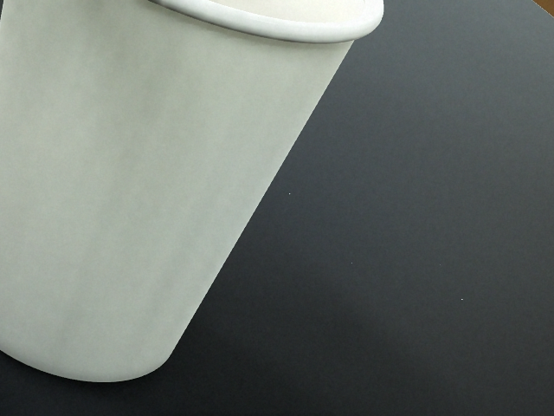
Between the spot at pixel [408, 126] and the spot at pixel [326, 304], which is nearer the lens? Return JSON.
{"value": "spot at pixel [326, 304]"}

Between the spot at pixel [334, 96] and the spot at pixel [239, 405], which is nearer the lens? Return JSON.
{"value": "spot at pixel [239, 405]"}

Between the spot at pixel [488, 92] and the spot at pixel [270, 81], which is nearer the lens? Return JSON.
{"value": "spot at pixel [270, 81]"}

Under 30 centimetres from the camera, the spot at pixel [356, 106]? Return JSON.
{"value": false}

Calculate the distance from the spot at pixel [334, 96] to the spot at pixel [326, 304]. Give it in cm. Return JSON.
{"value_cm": 15.9}

